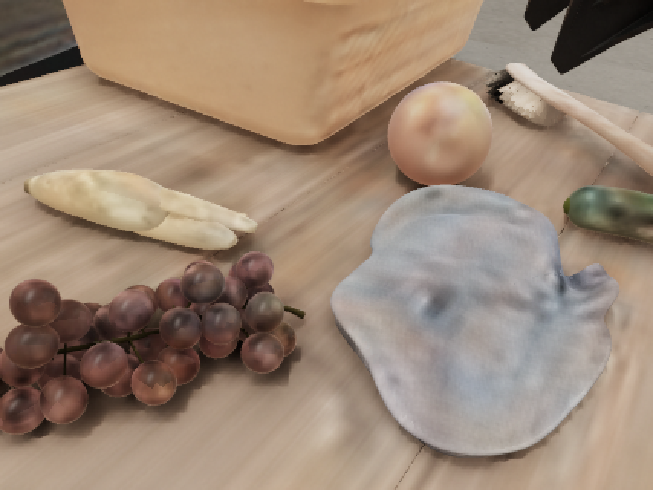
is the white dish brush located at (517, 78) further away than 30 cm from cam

yes

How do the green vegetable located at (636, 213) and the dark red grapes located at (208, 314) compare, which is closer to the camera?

the dark red grapes

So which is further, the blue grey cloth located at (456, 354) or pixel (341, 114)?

pixel (341, 114)

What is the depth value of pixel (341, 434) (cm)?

about 24.3 cm

